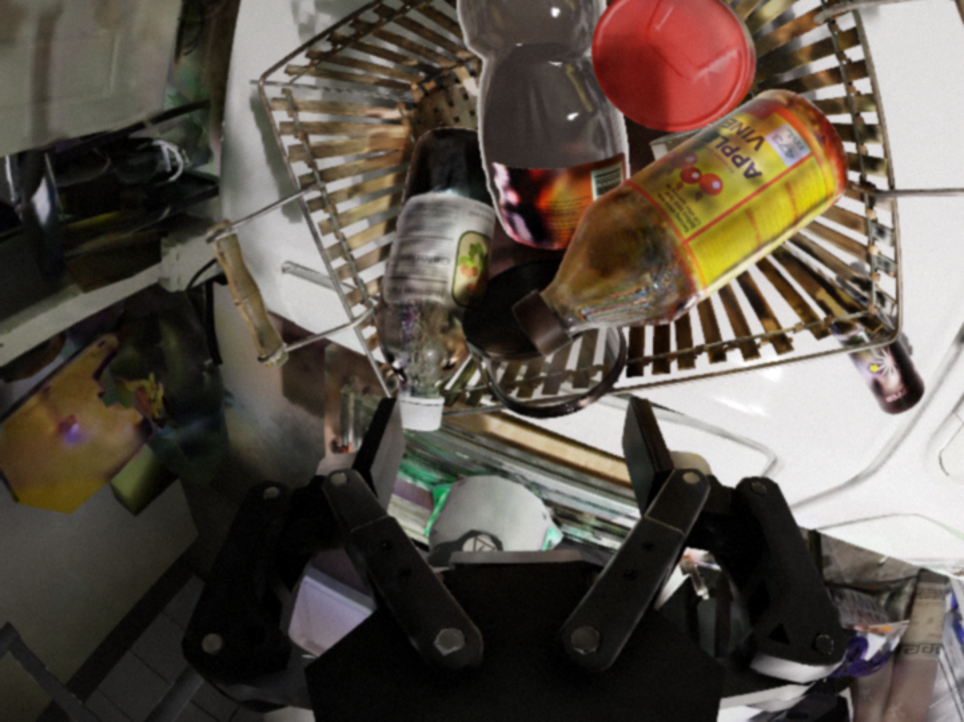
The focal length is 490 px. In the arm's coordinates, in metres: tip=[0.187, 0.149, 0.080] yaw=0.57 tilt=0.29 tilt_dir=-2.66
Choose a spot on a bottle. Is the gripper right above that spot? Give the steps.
Bottle: pixel (414, 340)
Going straight down, the gripper lands at: (547, 338)
Error right in the picture ≈ -0.083 m
Error up in the picture ≈ -0.026 m
Picture right, in the arm's axes = (cos(yaw), sin(yaw)) = (cos(0.57), sin(0.57)) = (0.842, 0.540)
Picture up, in the arm's axes = (-sin(yaw), cos(yaw)) = (-0.540, 0.842)
Move = error right · picture right + error up · picture up = -0.083 · (0.842, 0.540) + (-0.026) · (-0.540, 0.842) = (-0.056, -0.067) m
New position = tip + move = (0.187, 0.149) + (-0.056, -0.067) = (0.131, 0.082) m
Length of the move = √((-0.056)² + (-0.067)²) = 0.087 m
Lined up (within 0.02 m)? 0.087 ≥ 0.02, so no
